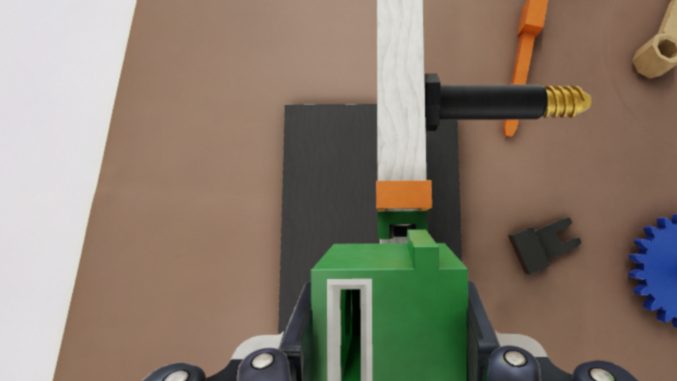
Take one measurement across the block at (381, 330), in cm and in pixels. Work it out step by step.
Actual span ~ 4.8 cm
Opposite edges: (312, 330), (466, 330)
Span in pixels = 466 - 312 = 154 px
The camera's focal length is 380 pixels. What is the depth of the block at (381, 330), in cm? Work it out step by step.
Depth = focal length * actual span / span in pixels = 380 * 4.8 / 154 = 11.8 cm
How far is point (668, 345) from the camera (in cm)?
36.5
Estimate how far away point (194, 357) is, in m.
0.36
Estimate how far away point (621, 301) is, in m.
0.37
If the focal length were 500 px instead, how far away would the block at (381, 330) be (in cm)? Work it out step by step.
Depth = focal length * actual span / span in pixels = 500 * 4.8 / 154 = 15.6 cm
